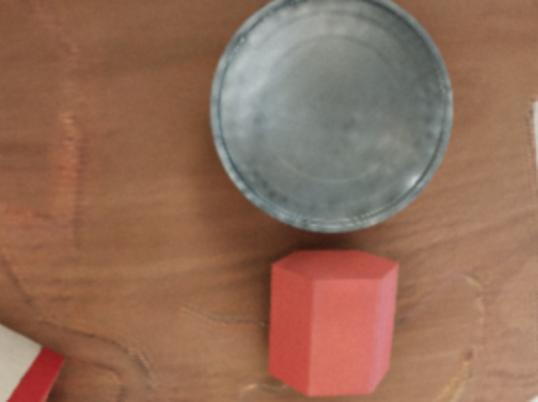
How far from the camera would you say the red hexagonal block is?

0.179m

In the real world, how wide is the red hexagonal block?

0.041m

